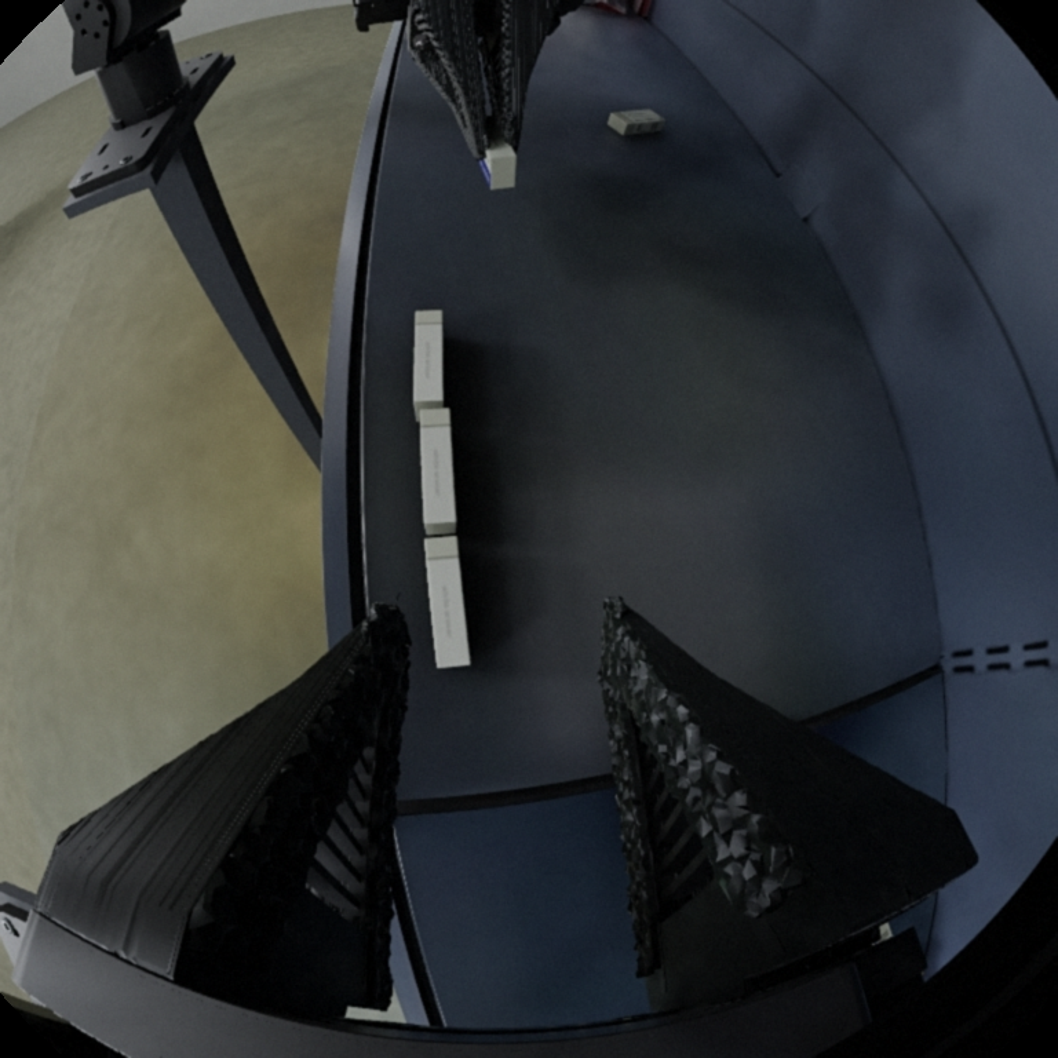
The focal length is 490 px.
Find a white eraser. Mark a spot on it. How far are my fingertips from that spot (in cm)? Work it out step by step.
Where the fingertips would meet: pixel (502, 627), depth ≈ 9.9 cm
White eraser: pixel (431, 447), depth ≈ 16.1 cm
Ahead = object depth − fingertip depth = 16.1 − 9.9 = 6.2 cm
Right of the fingertips ≈ -2.7 cm
Down from the fingertips ≈ -4.8 cm
Straight-line distance = √(ahead² + right² + down²) = √(6.2² + (-2.7)² + (-4.8)²) = 8.3 cm
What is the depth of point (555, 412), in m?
0.19
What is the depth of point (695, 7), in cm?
27.4
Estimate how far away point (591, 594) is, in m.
0.18
